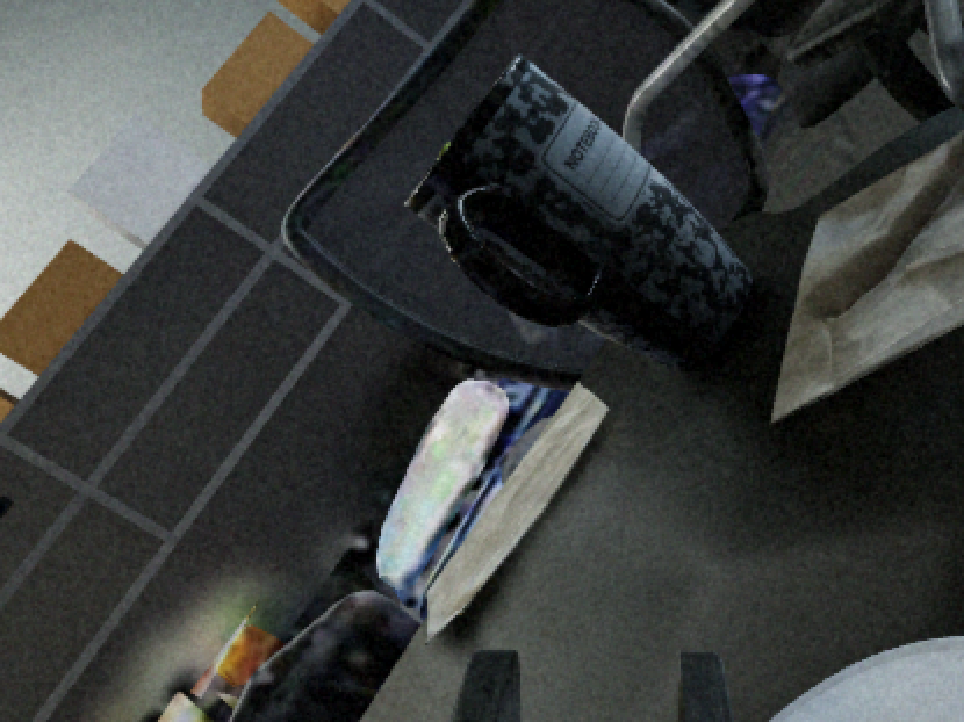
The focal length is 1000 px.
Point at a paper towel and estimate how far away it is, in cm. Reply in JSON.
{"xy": [537, 491], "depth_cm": 57.3}
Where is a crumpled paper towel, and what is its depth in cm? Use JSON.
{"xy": [904, 240], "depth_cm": 37.2}
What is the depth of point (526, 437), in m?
1.009
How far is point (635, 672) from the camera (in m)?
0.352
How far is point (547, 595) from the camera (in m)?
0.466
